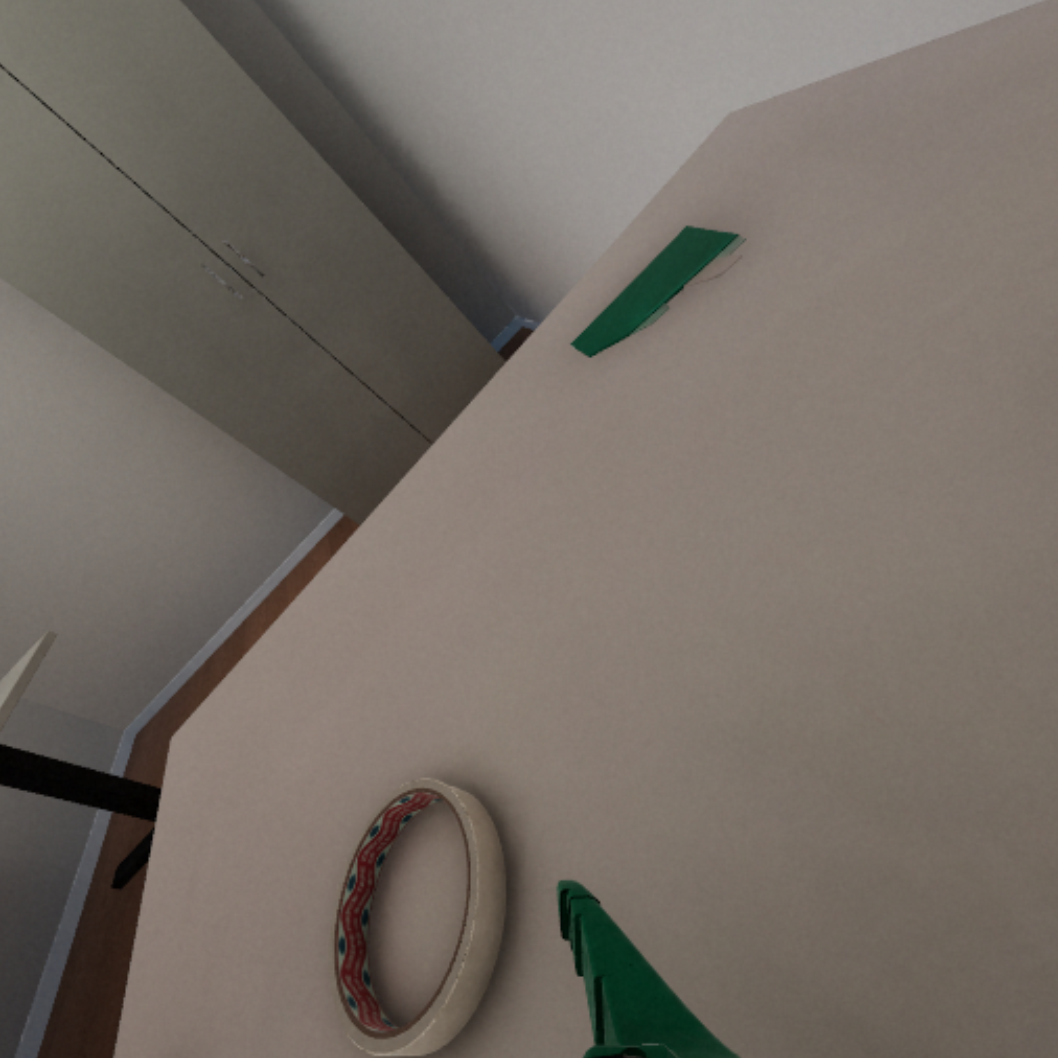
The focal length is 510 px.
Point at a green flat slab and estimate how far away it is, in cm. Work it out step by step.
Pixel: (697, 264)
Endpoints: (606, 348), (723, 232)
Apparent span = √((723 − 606)² + (348 − 232)²) = 165 px
Actual span ≈ 13.2 cm
Depth = focal length × actual span / apparent span = 510 × 13.2 / 165 = 40.8 cm
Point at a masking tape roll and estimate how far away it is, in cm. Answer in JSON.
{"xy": [348, 979], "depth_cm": 22.2}
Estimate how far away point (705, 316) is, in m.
0.37
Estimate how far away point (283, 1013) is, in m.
0.25
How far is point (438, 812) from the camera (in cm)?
26.1
